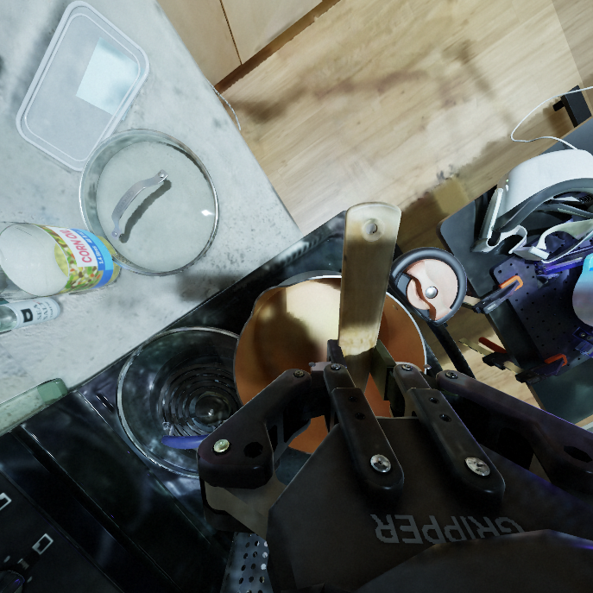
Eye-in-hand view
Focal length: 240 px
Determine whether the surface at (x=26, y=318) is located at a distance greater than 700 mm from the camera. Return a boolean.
False
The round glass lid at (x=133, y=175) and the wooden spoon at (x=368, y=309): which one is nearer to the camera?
The wooden spoon
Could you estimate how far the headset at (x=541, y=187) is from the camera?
Around 416 mm
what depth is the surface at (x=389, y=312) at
Around 349 mm
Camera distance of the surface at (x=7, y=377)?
Around 467 mm
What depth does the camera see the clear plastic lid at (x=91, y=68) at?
Around 398 mm
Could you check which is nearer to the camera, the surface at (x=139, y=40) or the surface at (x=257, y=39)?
The surface at (x=139, y=40)
